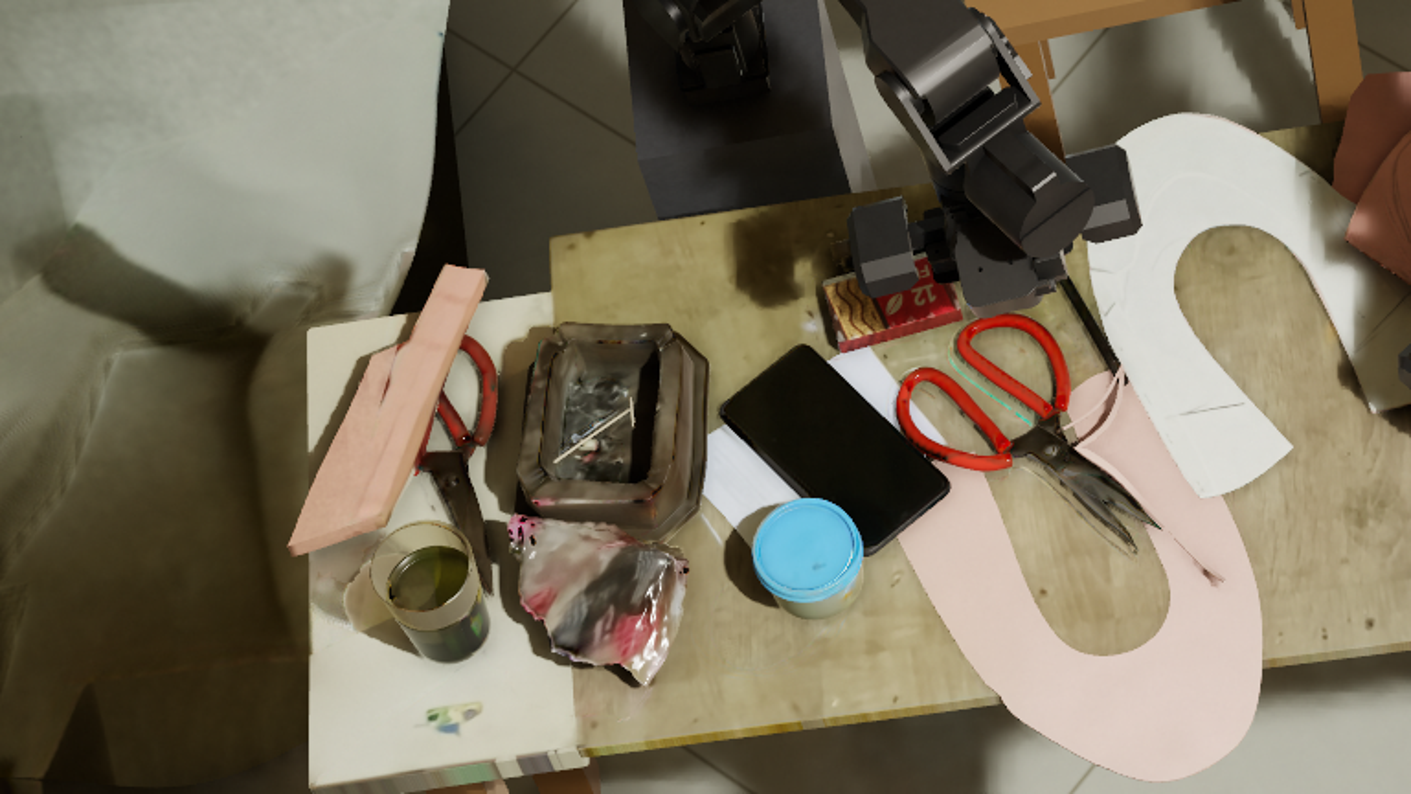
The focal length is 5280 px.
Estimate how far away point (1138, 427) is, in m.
3.53
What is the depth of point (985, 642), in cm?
347.2
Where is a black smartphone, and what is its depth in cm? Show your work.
Pixel: (803, 449)
Endpoints: (793, 491), (875, 408)
Apparent span = √((875 - 793)² + (491 - 408)²) = 117 px
Actual span ≈ 8.1 cm
Distance from the camera = focal length · actual span / apparent span = 5280 · 8.1 / 117 = 365.5 cm
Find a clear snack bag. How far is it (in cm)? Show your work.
Pixel: (616, 590)
Endpoints: (520, 567), (679, 621)
Apparent span = √((679 - 520)² + (621 - 567)²) = 168 px
Actual span ≈ 11.7 cm
Distance from the camera = focal length · actual span / apparent span = 5280 · 11.7 / 168 = 367.7 cm
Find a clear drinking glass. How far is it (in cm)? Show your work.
Pixel: (440, 612)
Endpoints: (401, 525), (468, 659)
Apparent span = √((468 - 401)² + (659 - 525)²) = 150 px
Actual span ≈ 10.5 cm
Distance from the camera = focal length · actual span / apparent span = 5280 · 10.5 / 150 = 369.6 cm
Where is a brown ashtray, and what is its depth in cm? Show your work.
Pixel: (629, 480)
Endpoints: (521, 419), (707, 440)
Apparent span = √((707 - 521)² + (440 - 419)²) = 187 px
Actual span ≈ 12.7 cm
Distance from the camera = focal length · actual span / apparent span = 5280 · 12.7 / 187 = 358.6 cm
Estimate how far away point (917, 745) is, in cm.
413.0
